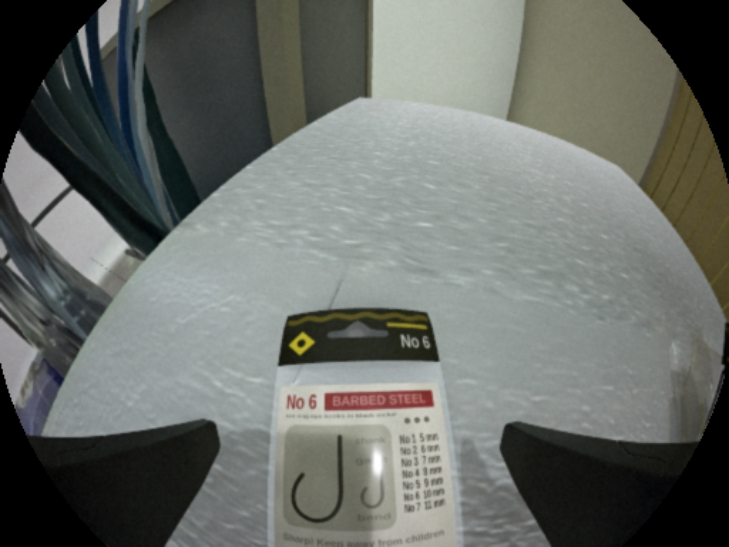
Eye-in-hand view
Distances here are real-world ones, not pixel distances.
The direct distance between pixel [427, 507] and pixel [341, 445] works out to 38mm.
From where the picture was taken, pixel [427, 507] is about 59mm away.
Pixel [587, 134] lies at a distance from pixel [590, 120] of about 60mm.
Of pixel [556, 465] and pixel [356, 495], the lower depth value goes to pixel [556, 465].
